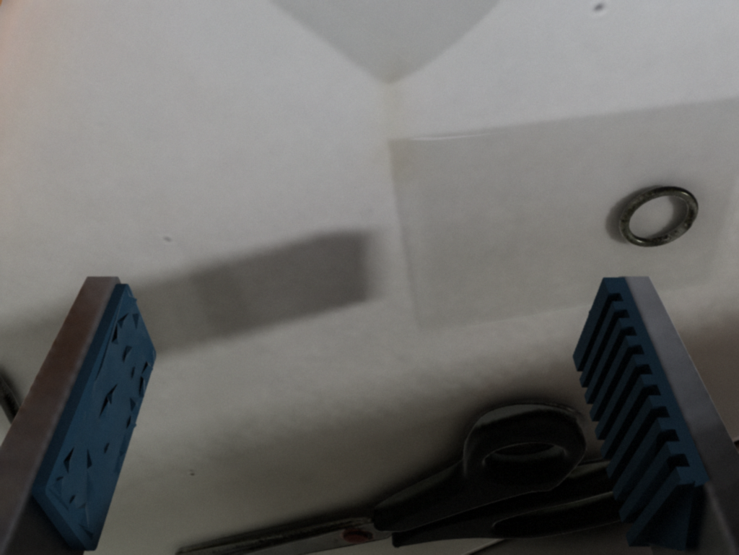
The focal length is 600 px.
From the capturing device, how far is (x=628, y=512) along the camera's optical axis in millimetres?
102

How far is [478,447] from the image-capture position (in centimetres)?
20.1

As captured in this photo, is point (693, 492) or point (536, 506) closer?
point (693, 492)

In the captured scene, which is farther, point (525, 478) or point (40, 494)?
point (525, 478)

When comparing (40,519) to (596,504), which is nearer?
(40,519)

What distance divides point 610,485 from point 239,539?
0.160 metres

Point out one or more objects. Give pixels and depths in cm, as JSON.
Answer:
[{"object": "black handled scissors", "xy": [429, 510], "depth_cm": 22.9}]

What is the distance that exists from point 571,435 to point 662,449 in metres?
0.110

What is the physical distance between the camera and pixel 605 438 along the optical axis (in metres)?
0.115

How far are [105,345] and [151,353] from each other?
21 mm

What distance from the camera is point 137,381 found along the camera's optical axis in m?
0.118

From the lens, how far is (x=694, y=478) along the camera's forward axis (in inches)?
3.33

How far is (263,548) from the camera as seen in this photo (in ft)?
0.884

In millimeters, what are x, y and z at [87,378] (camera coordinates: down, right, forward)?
(16, -46, 98)

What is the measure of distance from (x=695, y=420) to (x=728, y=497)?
12 millimetres

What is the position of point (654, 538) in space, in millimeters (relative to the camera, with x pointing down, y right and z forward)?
(42, 46, 97)

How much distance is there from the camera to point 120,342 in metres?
0.110

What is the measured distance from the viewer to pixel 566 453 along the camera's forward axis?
20.3 cm
